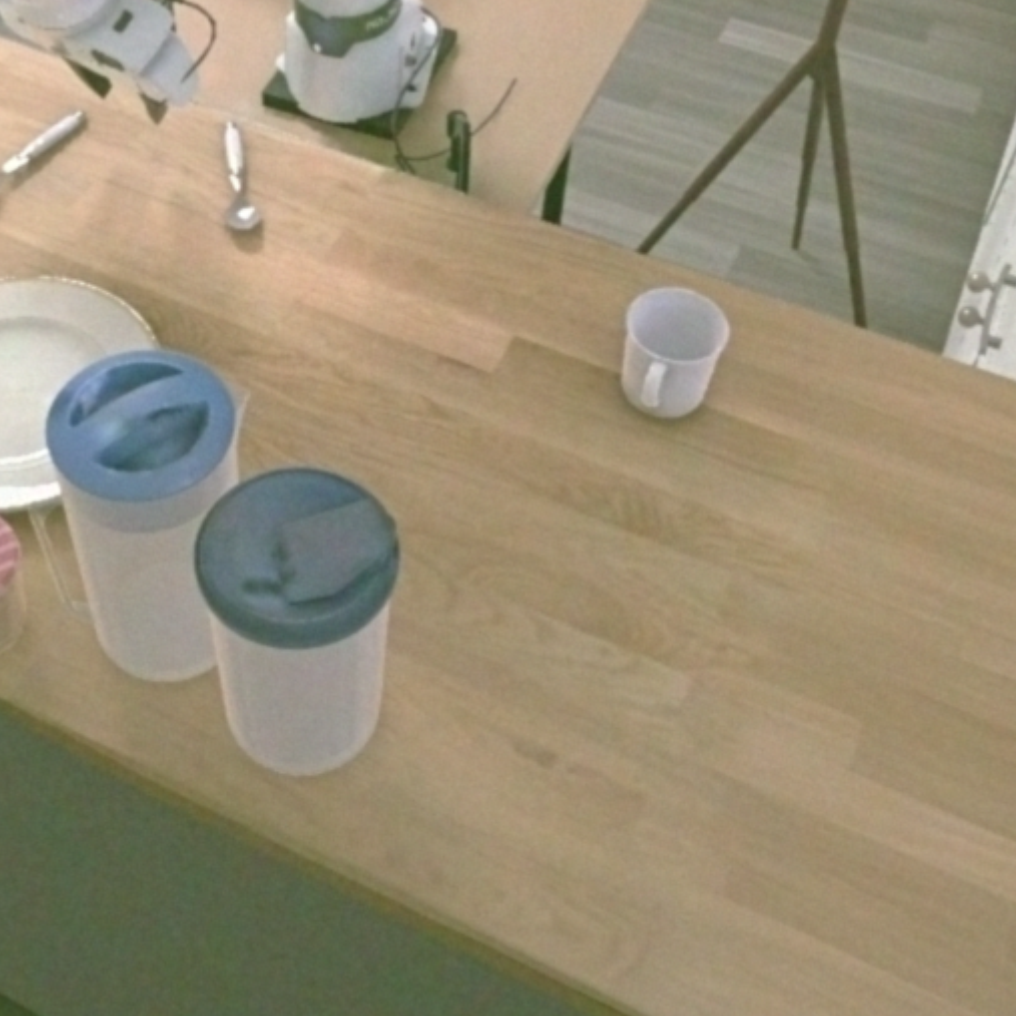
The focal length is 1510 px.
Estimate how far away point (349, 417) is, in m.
1.293
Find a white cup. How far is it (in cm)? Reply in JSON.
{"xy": [670, 351], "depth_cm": 132.6}
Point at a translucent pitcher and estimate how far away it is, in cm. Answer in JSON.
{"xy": [149, 572], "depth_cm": 100.4}
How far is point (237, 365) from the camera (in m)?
1.333
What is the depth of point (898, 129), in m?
2.934
